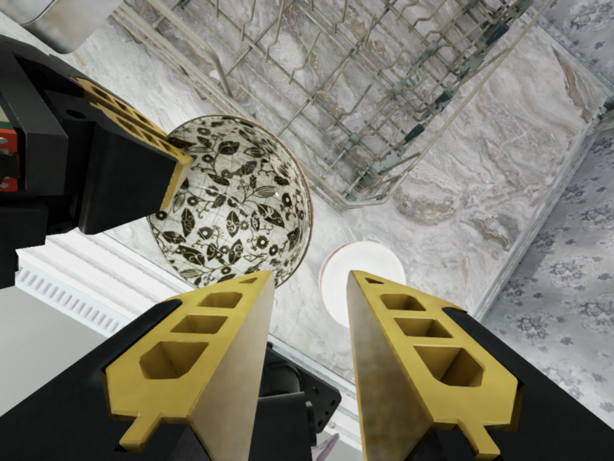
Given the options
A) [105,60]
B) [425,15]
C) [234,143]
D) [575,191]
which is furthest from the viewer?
[575,191]

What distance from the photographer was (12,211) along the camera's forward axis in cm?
7.3

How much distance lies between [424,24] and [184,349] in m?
0.56

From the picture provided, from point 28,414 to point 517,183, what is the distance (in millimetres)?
583

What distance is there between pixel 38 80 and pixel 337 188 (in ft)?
1.09

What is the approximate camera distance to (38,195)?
0.08m

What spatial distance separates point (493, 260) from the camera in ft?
1.38

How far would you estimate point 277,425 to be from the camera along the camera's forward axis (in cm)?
23.1

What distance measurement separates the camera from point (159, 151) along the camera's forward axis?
118 millimetres

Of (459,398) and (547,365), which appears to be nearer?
(459,398)

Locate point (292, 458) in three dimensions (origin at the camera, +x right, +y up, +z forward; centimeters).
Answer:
(-1.3, -20.5, 21.1)

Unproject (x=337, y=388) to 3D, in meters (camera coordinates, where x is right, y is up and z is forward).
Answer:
(0.053, -0.270, 0.403)

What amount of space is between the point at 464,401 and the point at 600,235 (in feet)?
1.94

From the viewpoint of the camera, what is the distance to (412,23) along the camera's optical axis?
395mm

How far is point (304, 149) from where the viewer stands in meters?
0.38

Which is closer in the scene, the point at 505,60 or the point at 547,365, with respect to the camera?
the point at 547,365

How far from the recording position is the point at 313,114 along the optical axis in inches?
14.93
